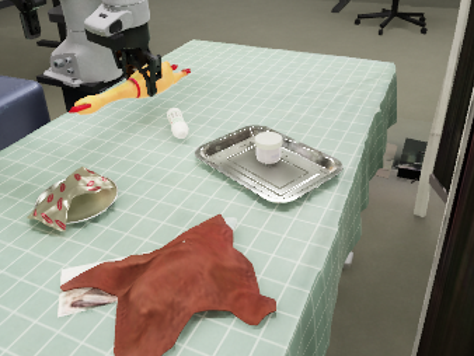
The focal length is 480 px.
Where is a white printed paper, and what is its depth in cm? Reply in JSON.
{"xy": [79, 297], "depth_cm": 65.0}
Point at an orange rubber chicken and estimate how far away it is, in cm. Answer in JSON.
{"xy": [133, 83], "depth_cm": 104.8}
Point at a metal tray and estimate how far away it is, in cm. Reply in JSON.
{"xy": [305, 170], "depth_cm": 91.4}
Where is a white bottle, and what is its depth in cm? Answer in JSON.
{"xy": [174, 114], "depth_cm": 107.6}
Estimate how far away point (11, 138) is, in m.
1.228
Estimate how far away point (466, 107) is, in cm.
157.5
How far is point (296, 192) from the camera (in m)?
0.851
